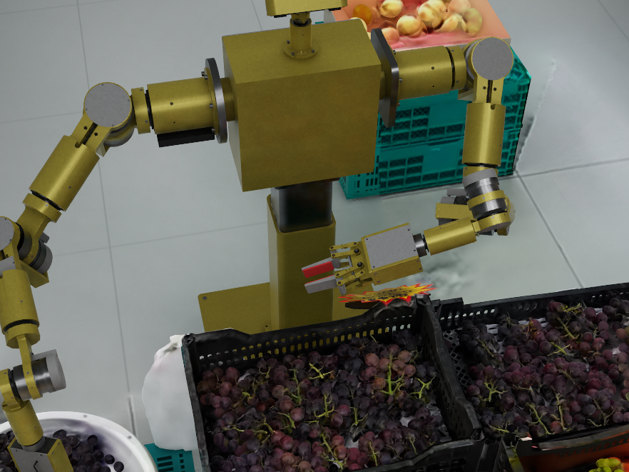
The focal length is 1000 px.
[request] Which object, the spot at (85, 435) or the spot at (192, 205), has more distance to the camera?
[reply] spot at (192, 205)
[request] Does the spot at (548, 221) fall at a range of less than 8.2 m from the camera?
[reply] yes
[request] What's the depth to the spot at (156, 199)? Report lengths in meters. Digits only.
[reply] 3.56
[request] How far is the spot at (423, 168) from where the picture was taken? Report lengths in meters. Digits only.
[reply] 3.54
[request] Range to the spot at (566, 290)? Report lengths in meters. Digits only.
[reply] 2.26
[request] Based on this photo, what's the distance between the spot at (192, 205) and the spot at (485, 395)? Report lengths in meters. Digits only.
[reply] 1.71
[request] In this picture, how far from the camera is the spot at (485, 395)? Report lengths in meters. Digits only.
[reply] 2.08
